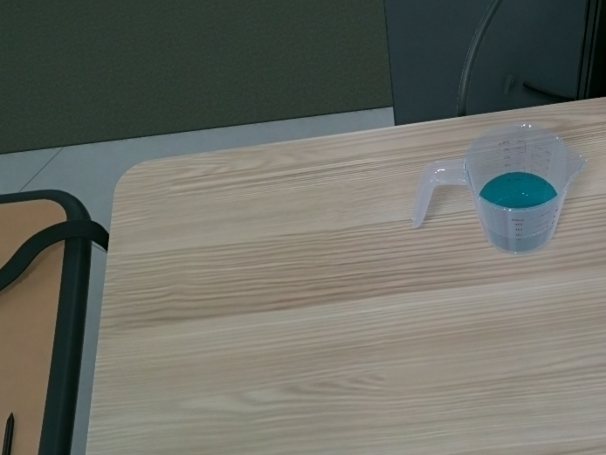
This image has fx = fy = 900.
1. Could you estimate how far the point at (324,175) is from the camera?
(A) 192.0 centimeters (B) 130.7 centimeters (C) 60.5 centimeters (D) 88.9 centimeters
D
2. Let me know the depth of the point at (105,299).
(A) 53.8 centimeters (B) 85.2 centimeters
B
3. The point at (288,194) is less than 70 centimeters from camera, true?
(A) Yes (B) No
B
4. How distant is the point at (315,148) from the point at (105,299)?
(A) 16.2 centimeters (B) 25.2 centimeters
B
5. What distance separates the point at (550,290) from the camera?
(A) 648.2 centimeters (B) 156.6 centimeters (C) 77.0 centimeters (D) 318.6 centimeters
C
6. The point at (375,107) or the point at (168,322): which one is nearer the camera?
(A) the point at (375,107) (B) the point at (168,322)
B
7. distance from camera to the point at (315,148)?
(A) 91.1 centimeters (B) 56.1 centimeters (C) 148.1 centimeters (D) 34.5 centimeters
A
